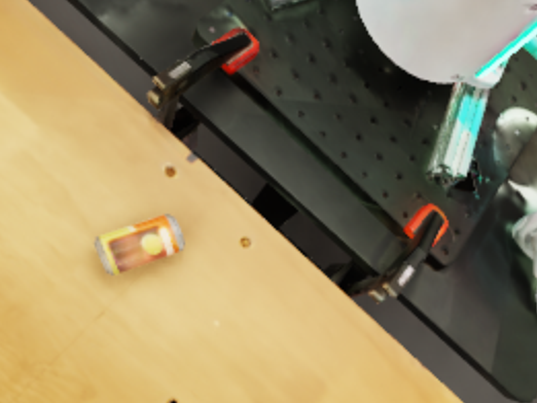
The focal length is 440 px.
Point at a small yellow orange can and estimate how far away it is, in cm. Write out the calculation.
Location: (157, 245)
Endpoints: (101, 257), (180, 231)
Span in pixels = √((180 - 101)² + (257 - 231)²) = 83 px
Actual span ≈ 5.3 cm
Distance from the camera = focal length × actual span / span in pixels = 440 × 5.3 / 83 = 28.1 cm
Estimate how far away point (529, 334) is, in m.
0.43
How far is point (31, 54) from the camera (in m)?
0.32
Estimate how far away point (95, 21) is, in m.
0.35
